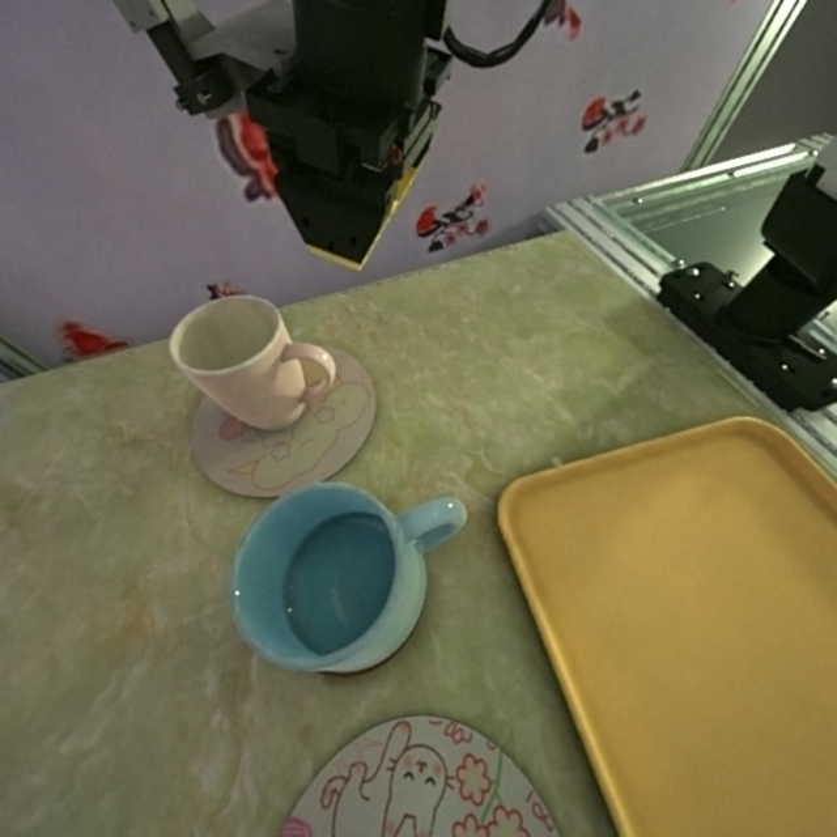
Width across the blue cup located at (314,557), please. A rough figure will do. 11 centimeters.
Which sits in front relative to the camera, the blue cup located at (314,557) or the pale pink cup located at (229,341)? The blue cup.
